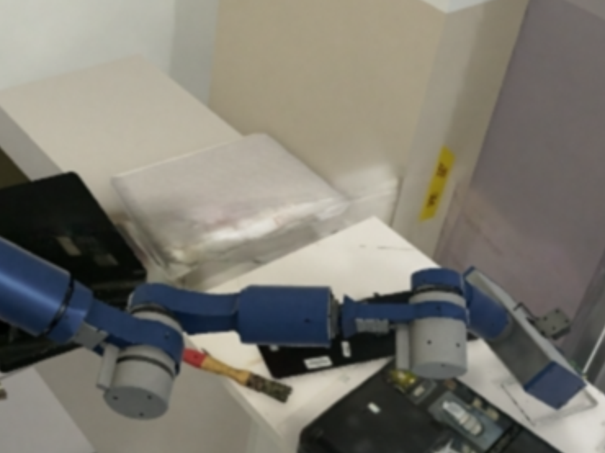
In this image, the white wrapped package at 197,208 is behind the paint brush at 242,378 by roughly 0.403 meters.
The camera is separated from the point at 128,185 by 1.522 meters.
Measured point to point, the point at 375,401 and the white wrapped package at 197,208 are 0.556 meters apart.
